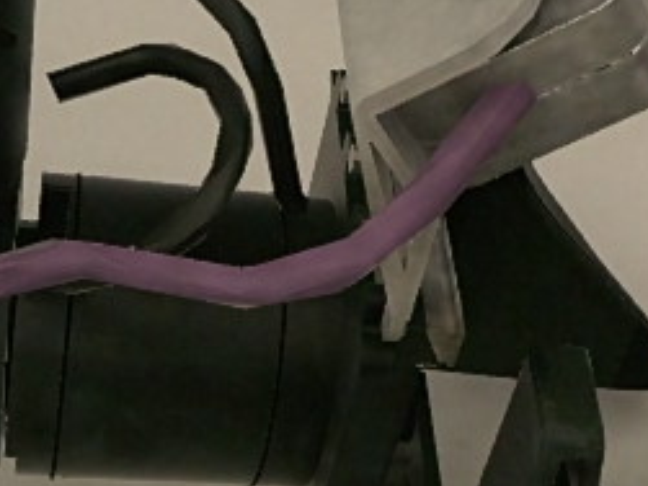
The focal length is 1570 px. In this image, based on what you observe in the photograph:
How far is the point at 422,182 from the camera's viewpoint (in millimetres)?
228

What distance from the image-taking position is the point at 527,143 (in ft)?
0.79

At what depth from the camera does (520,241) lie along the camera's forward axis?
35.8 cm

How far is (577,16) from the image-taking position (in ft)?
0.74

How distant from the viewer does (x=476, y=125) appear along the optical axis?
0.23 metres

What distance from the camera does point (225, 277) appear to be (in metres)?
0.22

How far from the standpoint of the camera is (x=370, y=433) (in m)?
0.28

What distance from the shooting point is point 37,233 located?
0.29m

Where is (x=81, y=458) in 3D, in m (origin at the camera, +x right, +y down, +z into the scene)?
(-0.043, 0.038, 0.288)

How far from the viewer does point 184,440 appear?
0.940 ft
